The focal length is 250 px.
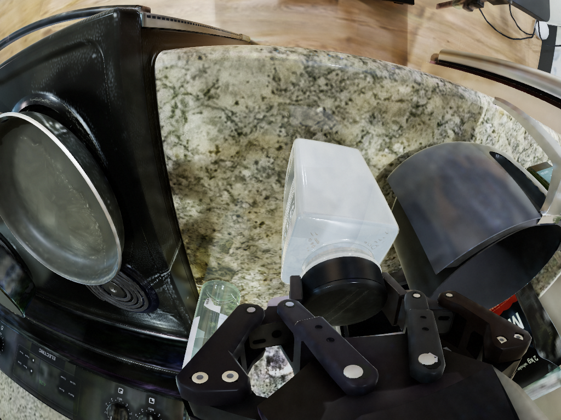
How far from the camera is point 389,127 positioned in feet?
0.842

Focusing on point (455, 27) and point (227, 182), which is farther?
point (455, 27)

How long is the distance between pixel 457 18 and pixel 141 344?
1761mm

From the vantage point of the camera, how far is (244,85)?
23.4 cm

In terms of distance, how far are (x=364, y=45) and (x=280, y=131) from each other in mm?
1002

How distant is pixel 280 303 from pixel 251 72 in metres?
0.219

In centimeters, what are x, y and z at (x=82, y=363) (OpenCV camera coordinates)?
(-44.5, 34.7, 35.6)

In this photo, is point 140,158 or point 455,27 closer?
point 140,158

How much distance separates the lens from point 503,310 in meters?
0.357

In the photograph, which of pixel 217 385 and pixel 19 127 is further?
pixel 19 127

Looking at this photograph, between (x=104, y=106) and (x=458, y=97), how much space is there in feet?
1.297

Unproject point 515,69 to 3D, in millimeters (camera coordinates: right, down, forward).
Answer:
(719, -430, 427)

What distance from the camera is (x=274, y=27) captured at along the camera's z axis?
2.898 ft

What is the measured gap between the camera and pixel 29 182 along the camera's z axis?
226mm

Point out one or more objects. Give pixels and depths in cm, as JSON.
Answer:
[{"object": "oven door", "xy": [196, 27], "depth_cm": 31.7}, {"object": "frying pan", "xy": [63, 214], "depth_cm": 26.0}, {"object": "sea salt jar", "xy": [333, 209], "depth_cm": 15.5}, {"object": "appliance door", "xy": [515, 71], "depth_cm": 42.7}]

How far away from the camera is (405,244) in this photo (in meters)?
0.262

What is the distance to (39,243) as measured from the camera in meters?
0.276

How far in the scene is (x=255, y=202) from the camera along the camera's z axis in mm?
323
